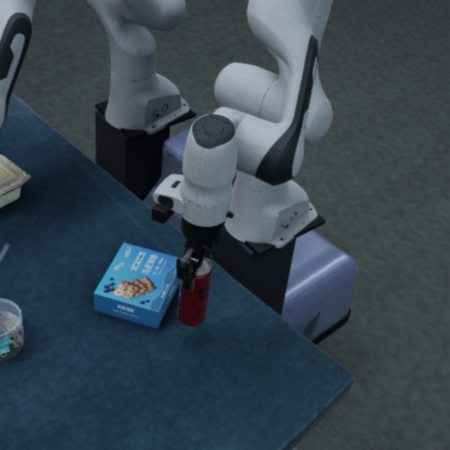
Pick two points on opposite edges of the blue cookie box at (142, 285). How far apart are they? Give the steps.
True size ≈ 14.6 cm
Endpoints: (105, 274), (174, 295)
Apparent size = √((174 - 105)² + (295 - 274)²) = 72 px
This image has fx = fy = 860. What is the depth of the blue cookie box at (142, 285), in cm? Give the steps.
Depth = focal length × true size / apparent size = 860 × 14.6 / 72 = 174.4 cm
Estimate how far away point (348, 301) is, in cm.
249.5
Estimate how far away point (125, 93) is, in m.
2.130
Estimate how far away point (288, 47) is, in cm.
142.7
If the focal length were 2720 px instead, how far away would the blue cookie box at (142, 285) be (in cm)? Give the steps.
Depth = focal length × true size / apparent size = 2720 × 14.6 / 72 = 551.6 cm
